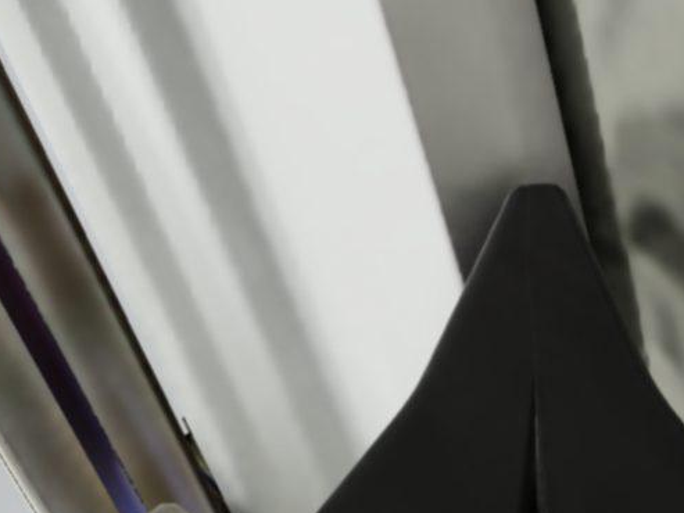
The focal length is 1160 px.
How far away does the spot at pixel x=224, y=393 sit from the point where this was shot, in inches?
8.4
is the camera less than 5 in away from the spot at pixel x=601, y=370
yes
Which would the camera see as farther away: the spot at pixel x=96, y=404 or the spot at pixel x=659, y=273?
spot at pixel x=96, y=404
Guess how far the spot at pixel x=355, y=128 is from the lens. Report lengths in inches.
4.2
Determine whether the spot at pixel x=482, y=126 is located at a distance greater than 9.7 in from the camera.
no
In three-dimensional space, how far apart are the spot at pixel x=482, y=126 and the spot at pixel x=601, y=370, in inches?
1.4
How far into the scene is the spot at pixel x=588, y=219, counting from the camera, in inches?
4.6
